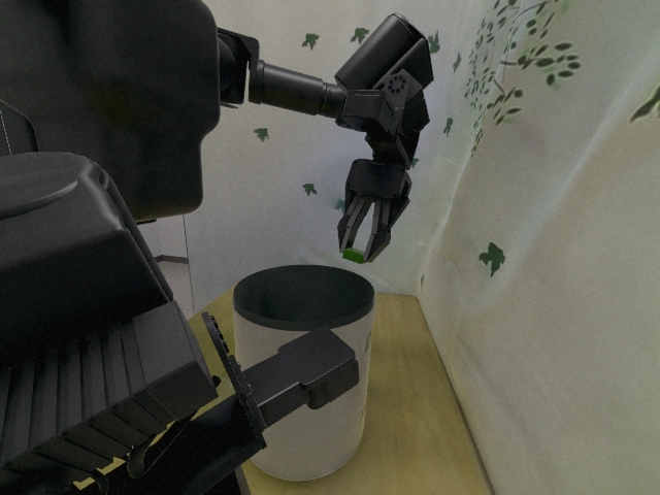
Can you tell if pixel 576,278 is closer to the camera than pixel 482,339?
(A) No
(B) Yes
(B) Yes

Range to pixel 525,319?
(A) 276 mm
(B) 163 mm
(A) 276 mm

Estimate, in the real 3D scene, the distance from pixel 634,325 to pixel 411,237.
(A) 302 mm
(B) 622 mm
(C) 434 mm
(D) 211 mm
(B) 622 mm

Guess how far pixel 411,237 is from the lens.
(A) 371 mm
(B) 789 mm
(B) 789 mm

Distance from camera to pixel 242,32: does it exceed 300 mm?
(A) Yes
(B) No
(A) Yes

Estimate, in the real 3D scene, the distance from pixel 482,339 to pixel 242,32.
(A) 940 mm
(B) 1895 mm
(A) 940 mm

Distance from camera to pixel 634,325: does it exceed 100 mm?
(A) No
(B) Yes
(B) Yes

